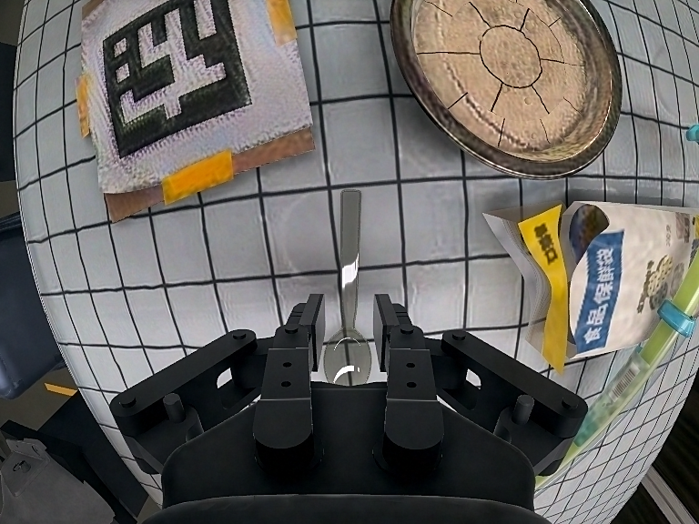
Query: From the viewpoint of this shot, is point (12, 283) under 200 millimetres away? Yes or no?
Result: No.
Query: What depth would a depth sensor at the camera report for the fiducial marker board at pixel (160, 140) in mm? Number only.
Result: 157
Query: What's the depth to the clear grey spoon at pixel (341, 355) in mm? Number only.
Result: 197
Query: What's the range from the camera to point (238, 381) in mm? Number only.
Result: 107
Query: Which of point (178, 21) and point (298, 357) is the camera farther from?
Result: point (178, 21)
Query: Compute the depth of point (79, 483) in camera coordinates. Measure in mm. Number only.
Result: 228
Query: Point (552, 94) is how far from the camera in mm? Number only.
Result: 131
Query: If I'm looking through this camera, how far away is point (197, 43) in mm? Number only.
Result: 142
